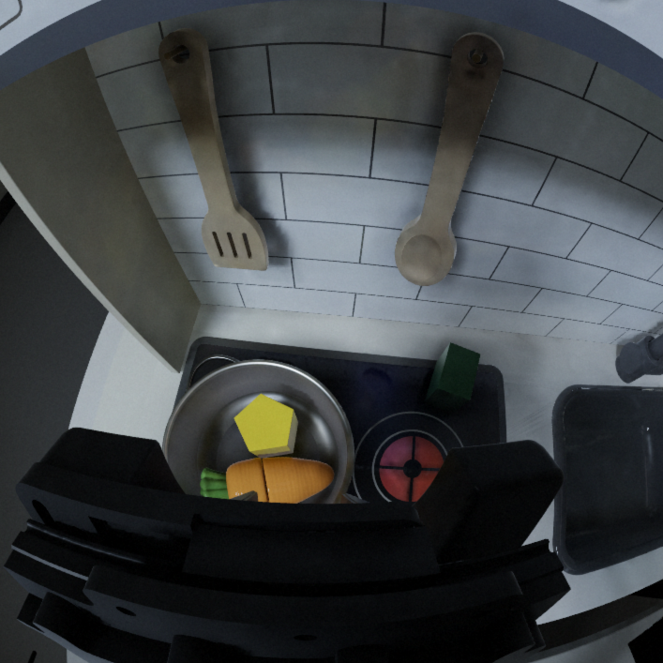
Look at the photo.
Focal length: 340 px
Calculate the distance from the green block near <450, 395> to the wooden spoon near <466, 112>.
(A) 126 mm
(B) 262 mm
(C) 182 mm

C

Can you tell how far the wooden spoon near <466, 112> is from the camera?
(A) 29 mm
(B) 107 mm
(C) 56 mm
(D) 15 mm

B

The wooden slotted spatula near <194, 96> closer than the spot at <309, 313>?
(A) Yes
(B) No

A

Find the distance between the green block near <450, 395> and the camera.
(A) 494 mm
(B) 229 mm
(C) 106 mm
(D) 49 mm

B

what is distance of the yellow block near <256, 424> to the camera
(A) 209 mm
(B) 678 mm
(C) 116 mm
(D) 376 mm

A

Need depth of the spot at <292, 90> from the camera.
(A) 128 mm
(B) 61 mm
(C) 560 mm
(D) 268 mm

A

